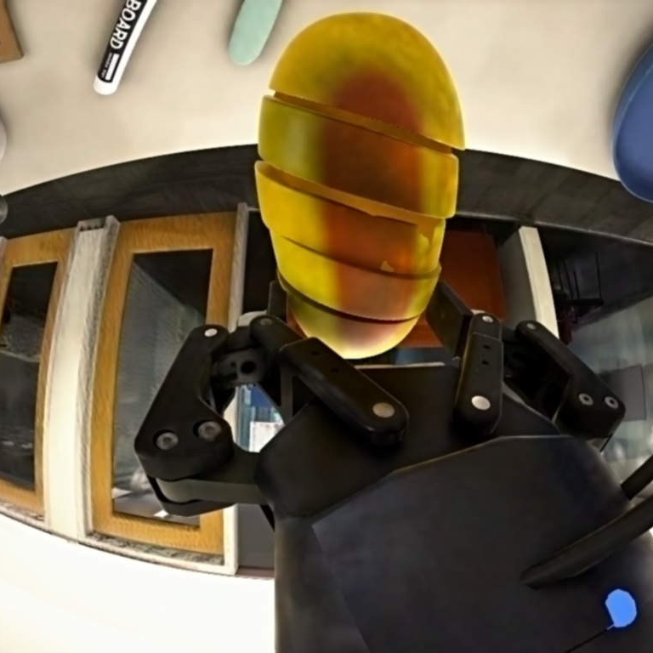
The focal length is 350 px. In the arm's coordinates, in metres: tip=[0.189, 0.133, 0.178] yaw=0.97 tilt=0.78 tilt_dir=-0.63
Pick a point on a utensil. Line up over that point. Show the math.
Utensil: at (249, 25)
Going straight down, the gripper lands at: (343, 99)
Offset right in the image ≈ -0.059 m
Offset up in the image ≈ 0.065 m
Image right, in the arm's axes = (cos(yaw), sin(yaw)) = (cos(0.97), sin(0.97)) = (0.565, 0.825)
Image up, in the arm's axes = (-sin(yaw), cos(yaw)) = (-0.825, 0.565)
Move = offset right · image right + offset up · image up = -0.059 · (0.565, 0.825) + 0.065 · (-0.825, 0.565) = (-0.087, -0.012) m
Goal = tip + move = (0.189, 0.133) + (-0.087, -0.012) = (0.102, 0.121) m
Distance to move = √((-0.087)² + (-0.012)²) = 0.088 m
Lined up before moving (within 0.02 m)? 0.088 ≥ 0.02, so no
